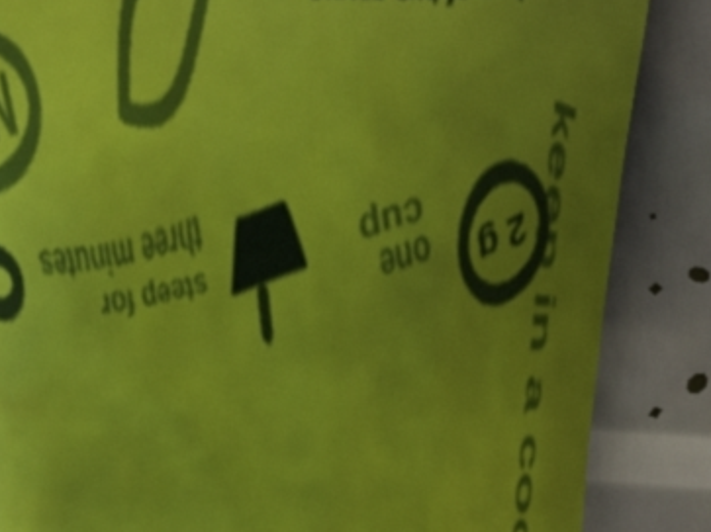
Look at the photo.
[INFO] the green packet at x=136, y=458 depth estimate (inches): 4.2
[INFO] direct distance pixel x=94, y=374–pixel x=271, y=337 (inches): 0.5
[INFO] the green packet at x=136, y=458 to pixel x=24, y=149 straight line (inches): 0.9
[INFO] distance from camera to pixel x=187, y=304 (inches): 4.1
